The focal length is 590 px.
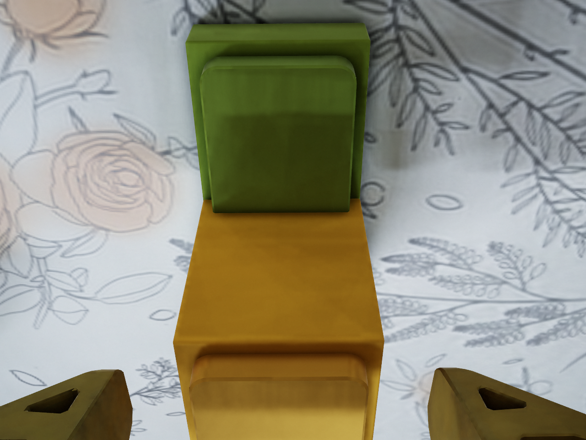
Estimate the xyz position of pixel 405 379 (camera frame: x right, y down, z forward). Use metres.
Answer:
(0.032, 0.045, 0.167)

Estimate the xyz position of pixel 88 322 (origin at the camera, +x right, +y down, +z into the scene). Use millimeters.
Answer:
(-53, 26, 153)

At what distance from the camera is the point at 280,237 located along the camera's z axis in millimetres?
109

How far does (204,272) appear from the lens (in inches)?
3.98

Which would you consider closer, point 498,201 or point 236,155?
point 236,155

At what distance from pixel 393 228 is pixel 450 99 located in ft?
0.108

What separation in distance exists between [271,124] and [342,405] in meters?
0.048

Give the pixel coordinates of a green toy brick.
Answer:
(282, 133)

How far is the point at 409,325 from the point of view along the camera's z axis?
0.506 feet

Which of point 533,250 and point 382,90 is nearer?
point 382,90

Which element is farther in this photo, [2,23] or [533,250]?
[533,250]

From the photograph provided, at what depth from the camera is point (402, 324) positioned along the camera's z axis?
154 mm

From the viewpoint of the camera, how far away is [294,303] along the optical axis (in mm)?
95

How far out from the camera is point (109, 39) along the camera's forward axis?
111 mm

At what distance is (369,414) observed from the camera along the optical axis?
9.8 centimetres

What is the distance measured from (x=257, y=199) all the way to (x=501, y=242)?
0.201 feet

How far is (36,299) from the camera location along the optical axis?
149mm

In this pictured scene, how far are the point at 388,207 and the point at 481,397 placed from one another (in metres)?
0.051
